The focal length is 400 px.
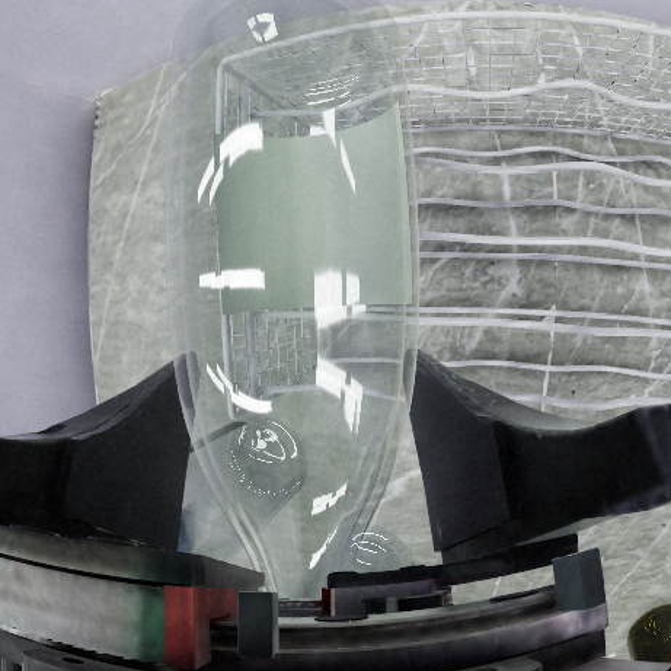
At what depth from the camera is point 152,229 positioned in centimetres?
39.3

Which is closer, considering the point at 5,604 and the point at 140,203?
the point at 5,604

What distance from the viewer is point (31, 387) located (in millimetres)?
398

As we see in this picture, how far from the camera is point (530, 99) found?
0.260 metres

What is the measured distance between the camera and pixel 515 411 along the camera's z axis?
8.6 cm

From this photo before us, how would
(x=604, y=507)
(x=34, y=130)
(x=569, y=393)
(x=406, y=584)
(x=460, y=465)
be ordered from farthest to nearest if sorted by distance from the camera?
(x=34, y=130) → (x=569, y=393) → (x=460, y=465) → (x=406, y=584) → (x=604, y=507)

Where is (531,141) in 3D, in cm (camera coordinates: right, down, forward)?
(15.6, -15.4, 26.6)

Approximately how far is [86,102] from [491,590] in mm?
776

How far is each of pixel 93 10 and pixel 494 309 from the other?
45.9 cm

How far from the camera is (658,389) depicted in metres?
0.250

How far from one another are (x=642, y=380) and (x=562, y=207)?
0.149 metres

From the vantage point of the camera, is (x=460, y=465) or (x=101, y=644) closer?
(x=101, y=644)

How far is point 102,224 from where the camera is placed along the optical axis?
420 millimetres

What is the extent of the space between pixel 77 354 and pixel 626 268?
2.050ft

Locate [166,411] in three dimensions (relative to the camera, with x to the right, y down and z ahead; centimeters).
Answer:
(-5.2, 2.3, 11.4)

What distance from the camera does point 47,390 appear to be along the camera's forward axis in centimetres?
42.2

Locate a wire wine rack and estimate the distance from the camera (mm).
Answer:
(578, 130), 247 mm

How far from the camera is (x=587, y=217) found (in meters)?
0.259
